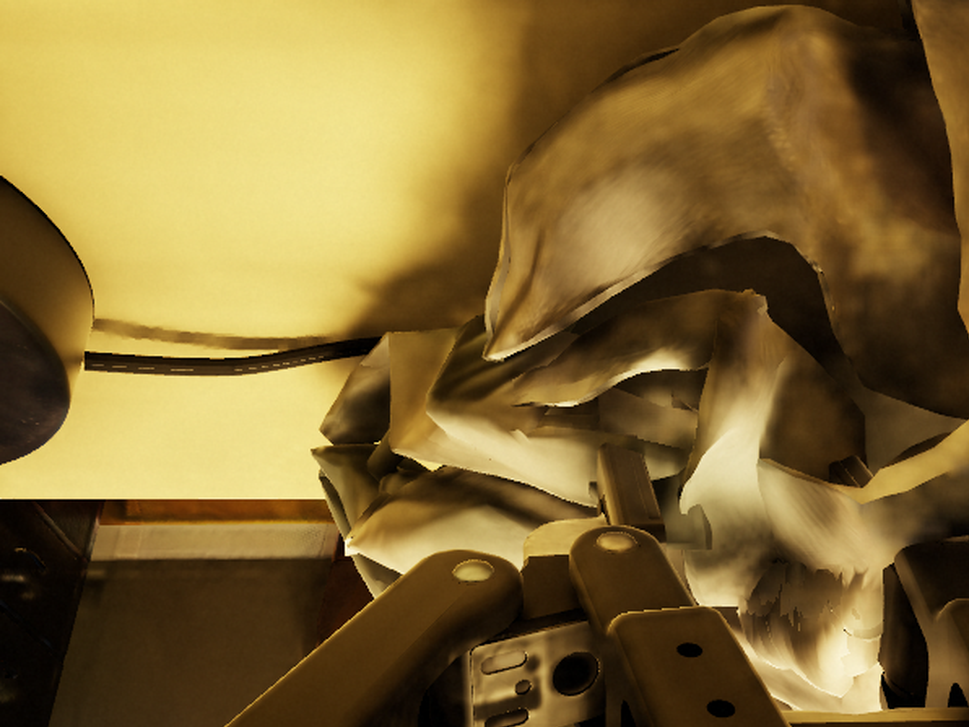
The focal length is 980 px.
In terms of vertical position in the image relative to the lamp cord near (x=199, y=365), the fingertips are further down.
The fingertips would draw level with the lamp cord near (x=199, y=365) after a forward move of 11.0 centimeters.
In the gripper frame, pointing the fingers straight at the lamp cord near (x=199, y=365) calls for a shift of 12.5 centimeters left and 1.5 centimeters down.
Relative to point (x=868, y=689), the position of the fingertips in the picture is higher.
